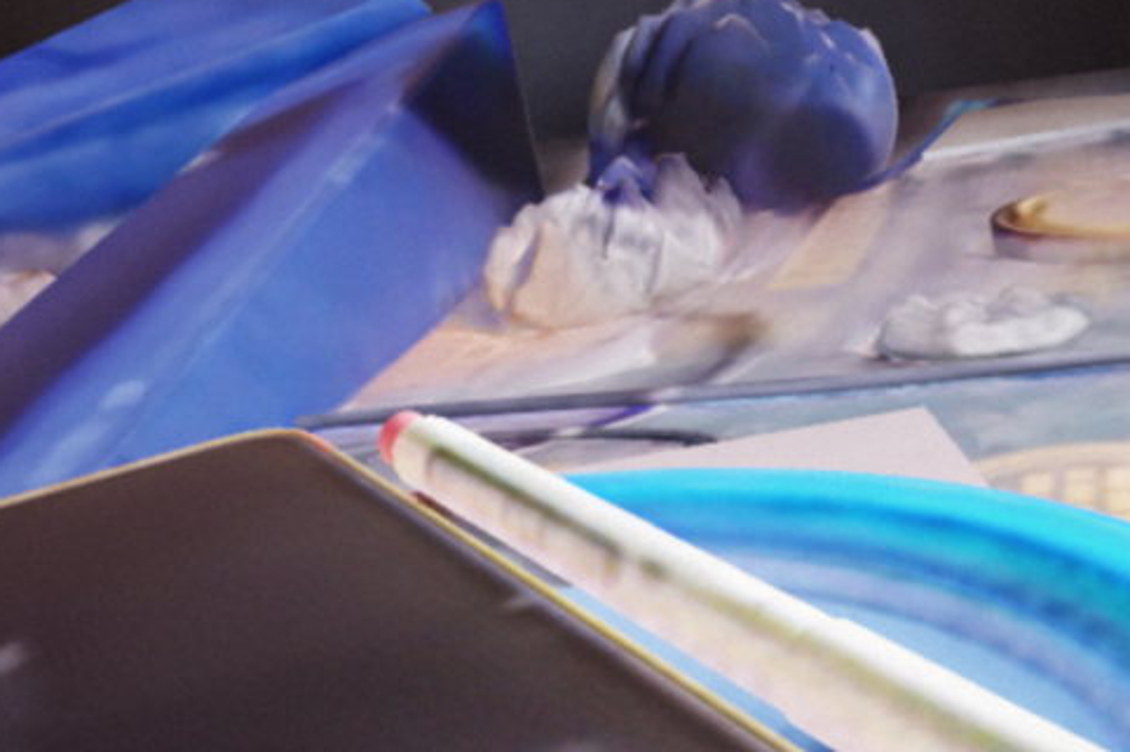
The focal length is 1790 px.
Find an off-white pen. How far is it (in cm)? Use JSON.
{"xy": [910, 706], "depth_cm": 15.7}
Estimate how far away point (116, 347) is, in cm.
106.8
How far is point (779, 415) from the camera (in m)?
1.010
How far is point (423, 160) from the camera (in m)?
1.464
